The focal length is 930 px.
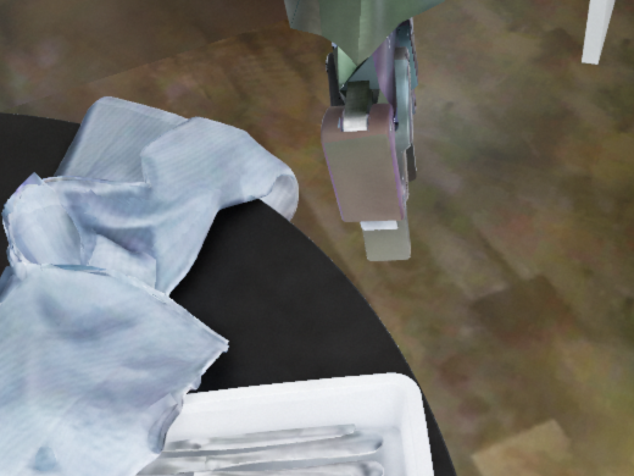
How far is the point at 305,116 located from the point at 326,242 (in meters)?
0.387

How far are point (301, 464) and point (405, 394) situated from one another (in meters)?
0.085

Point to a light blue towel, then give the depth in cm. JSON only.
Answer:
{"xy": [100, 370], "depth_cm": 61.6}

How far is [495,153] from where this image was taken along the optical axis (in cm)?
190.2

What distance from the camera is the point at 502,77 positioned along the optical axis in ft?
6.802

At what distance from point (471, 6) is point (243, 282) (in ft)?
5.620

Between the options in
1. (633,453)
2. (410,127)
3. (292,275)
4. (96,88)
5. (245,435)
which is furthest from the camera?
(96,88)

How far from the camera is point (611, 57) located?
2.085 metres

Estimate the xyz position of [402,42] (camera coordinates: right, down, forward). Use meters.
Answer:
(0.039, -0.088, 0.418)

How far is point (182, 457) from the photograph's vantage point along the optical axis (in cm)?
62.7

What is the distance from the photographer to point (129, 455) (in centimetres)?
56.4

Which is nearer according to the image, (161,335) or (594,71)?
(161,335)

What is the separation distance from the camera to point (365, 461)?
1.983 ft

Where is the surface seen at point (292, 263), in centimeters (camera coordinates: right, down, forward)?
(-2.0, 2.0, 74.4)

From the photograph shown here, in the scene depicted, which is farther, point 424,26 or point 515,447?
point 424,26

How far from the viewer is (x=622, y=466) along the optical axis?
4.574ft

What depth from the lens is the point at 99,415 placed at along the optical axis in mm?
582

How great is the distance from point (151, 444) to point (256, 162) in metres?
0.304
